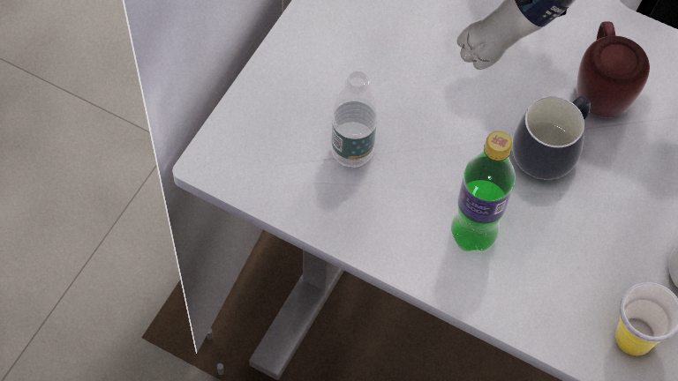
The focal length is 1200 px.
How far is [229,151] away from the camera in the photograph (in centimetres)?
163.1

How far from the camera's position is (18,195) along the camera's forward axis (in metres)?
2.380

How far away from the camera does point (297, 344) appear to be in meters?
2.218

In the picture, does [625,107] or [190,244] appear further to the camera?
[190,244]

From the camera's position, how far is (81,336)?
88.18 inches

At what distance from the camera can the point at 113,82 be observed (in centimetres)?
251.5

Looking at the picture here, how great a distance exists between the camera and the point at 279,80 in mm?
1689

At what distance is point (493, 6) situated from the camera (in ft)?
5.784

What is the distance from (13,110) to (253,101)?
0.977m

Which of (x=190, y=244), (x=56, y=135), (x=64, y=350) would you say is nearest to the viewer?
(x=190, y=244)

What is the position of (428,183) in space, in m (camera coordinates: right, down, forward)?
(0.121, -0.010, 1.616)

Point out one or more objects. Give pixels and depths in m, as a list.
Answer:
- clear water bottle (351,152): 1.581 m
- yellow cup (653,310): 1.489 m
- red mug (601,74): 1.602 m
- green soda bottle (484,190): 1.413 m
- dark blue mug (547,149): 1.552 m

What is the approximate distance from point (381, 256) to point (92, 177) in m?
1.013

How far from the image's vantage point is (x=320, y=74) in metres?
1.696

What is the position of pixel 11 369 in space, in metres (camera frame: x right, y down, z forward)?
(-0.604, 0.331, 2.204)

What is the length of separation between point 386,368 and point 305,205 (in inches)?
28.19

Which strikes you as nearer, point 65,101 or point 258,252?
point 258,252

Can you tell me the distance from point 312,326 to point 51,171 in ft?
2.040
